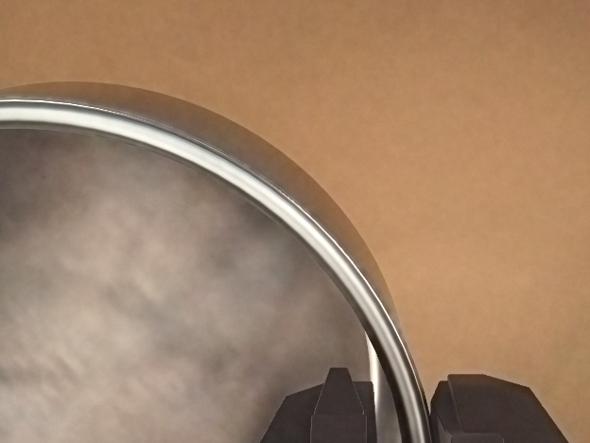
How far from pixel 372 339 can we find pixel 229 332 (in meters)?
0.037

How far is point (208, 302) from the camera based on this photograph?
193mm

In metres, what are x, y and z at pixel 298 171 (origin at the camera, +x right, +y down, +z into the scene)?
(0.000, -0.006, 0.178)

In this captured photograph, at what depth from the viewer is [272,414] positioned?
198 millimetres

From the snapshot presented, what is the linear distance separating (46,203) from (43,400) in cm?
3.0

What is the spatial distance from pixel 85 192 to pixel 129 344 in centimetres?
2.3

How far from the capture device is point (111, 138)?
15.7 cm

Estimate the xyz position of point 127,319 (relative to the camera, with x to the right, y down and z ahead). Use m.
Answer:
(-0.024, 0.014, 0.195)

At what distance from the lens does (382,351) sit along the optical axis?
6.37 inches

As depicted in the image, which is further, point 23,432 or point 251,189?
point 23,432

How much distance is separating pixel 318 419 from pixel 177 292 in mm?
42

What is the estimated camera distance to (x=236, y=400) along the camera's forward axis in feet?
0.649

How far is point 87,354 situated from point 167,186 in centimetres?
2.9

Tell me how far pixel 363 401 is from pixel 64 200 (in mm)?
52

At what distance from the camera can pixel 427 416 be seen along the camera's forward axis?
0.537 feet

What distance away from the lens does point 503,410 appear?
6.41 inches

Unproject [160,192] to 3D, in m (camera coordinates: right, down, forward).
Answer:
(-0.018, -0.004, 0.188)

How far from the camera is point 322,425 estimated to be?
0.516 feet

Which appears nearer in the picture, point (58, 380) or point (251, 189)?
point (251, 189)

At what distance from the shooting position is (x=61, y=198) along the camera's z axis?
0.190 m

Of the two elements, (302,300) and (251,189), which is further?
(302,300)
